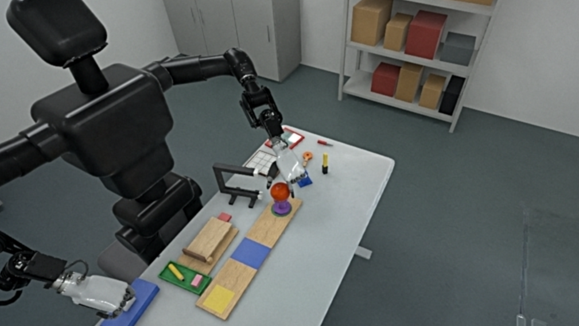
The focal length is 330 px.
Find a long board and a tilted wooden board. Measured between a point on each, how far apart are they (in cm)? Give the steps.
Long board: pixel (219, 300), depth ≈ 102.2 cm
Tilted wooden board: pixel (187, 264), depth ≈ 110.3 cm
Gap across the image ≈ 15.9 cm
Depth gap = 110.3 - 102.2 = 8.1 cm
Distance = sqrt(gap across the image^2 + depth gap^2) = sqrt(15.9^2 + 8.1^2) = 17.8 cm
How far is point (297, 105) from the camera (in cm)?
293.0
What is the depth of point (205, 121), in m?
2.73
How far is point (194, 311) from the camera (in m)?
1.01
